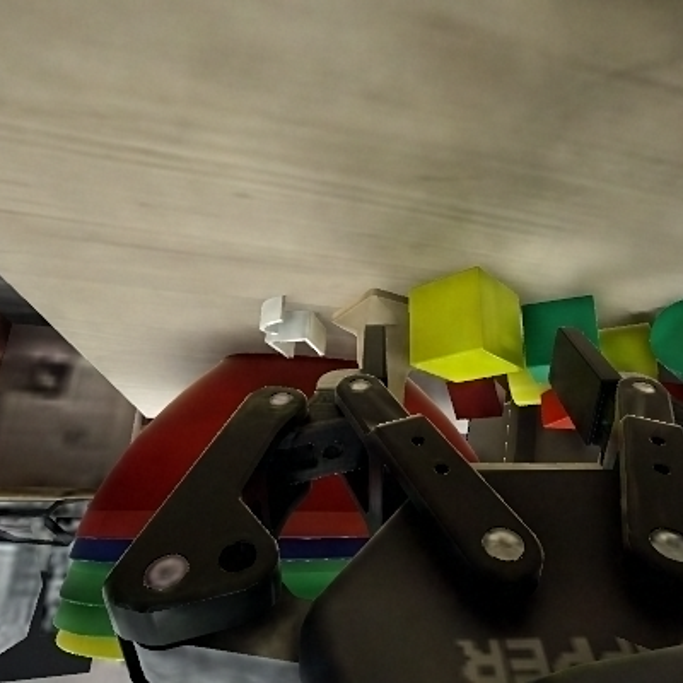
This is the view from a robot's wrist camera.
From the lens, the yellow bowl at (99,649) is about 16.3cm away.
From the lens, the yellow cube at (485,338) is about 15.5cm away.
From the lens, the dark red block at (470,400) is about 30.4cm away.
In reality, the yellow cube at (485,338) is 4.0cm wide.
